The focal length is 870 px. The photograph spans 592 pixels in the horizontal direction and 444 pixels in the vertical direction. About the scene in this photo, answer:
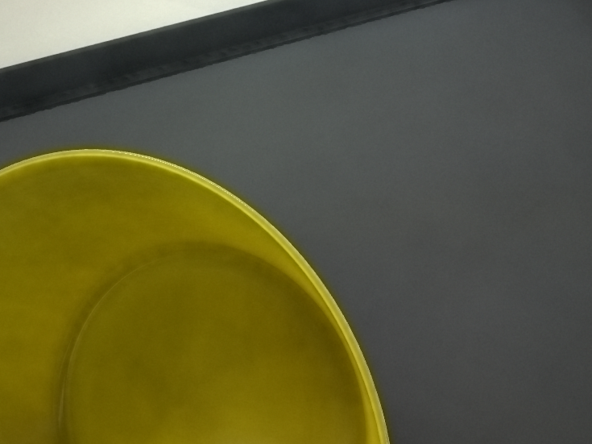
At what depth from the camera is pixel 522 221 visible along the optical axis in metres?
0.387

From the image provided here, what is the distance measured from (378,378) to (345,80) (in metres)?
0.170

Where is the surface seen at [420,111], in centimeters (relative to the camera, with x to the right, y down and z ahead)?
(6.2, -5.5, 43.2)

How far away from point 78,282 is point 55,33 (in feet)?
0.758

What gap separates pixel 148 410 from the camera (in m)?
0.308

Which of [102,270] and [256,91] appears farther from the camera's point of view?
[256,91]

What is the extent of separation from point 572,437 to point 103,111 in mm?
275

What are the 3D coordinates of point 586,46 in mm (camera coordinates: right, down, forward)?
(152, -92, 451)

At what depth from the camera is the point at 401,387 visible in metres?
0.344

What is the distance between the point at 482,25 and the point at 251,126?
0.139m

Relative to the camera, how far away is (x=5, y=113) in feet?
1.488

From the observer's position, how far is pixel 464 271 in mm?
374

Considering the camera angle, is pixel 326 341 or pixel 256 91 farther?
pixel 256 91

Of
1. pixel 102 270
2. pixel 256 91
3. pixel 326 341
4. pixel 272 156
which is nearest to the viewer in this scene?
pixel 326 341

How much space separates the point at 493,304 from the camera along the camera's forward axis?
363mm

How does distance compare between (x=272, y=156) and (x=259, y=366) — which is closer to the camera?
(x=259, y=366)

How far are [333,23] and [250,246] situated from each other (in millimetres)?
233

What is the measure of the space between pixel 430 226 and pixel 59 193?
182 millimetres

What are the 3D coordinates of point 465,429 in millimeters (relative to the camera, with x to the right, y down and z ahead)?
(65, 80, 331)

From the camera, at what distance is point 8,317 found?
302 millimetres

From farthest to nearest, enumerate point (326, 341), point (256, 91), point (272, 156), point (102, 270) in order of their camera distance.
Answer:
point (256, 91) > point (272, 156) > point (102, 270) > point (326, 341)

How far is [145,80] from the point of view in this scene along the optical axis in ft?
1.512

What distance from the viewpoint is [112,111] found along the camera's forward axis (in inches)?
17.67
